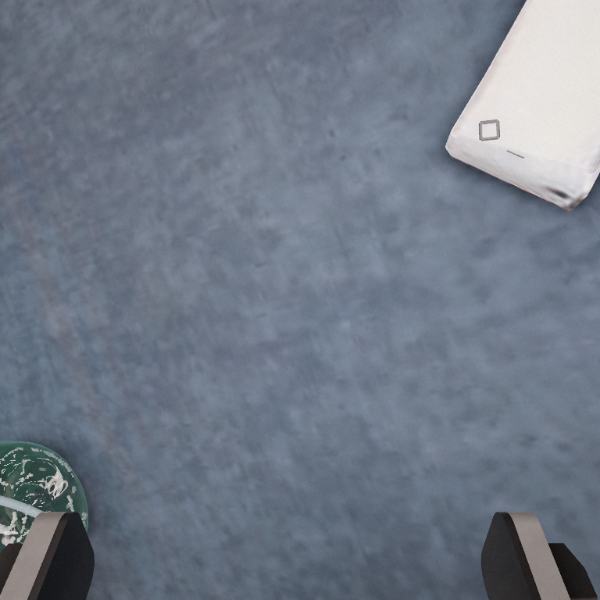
Tell me how far it is between pixel (280, 330) and pixel (191, 86). (in centimeters) A rough figure will do.
Answer:
Roughly 13 cm in a straight line.
Find the depth of pixel (280, 330). (in centimeters) A rough figure will do.
Answer:
Pixel (280, 330) sits about 26 cm away.
does pixel (477, 432) exceed 10 cm in distance from the camera
Answer:
yes
What's the 3D distance pixel (288, 484) to pixel (471, 441), in centimeters? A rough figure will do.
Answer:
Just about 9 cm.
Camera-to-pixel (288, 484) range, in centimeters? A rough figure will do.
Answer:
27 cm from the camera.
Can you tell how far pixel (191, 86) is from the camera, in centimeters? A rough figure will do.
Answer:
About 27 cm from the camera.
